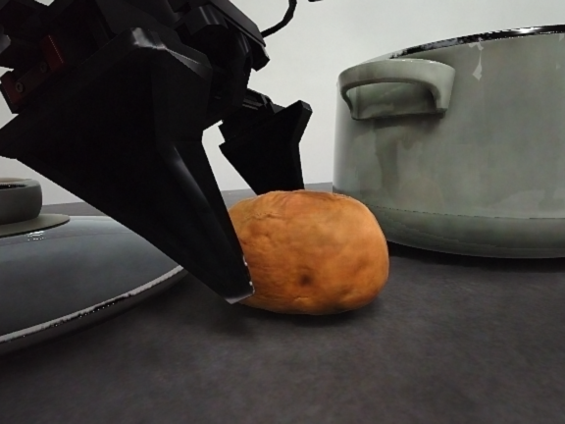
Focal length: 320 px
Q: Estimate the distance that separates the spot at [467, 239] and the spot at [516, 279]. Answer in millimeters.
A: ~34 mm
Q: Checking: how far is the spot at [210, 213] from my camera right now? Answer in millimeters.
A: ~105 mm
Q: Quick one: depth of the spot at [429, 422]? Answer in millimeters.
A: ~89 mm
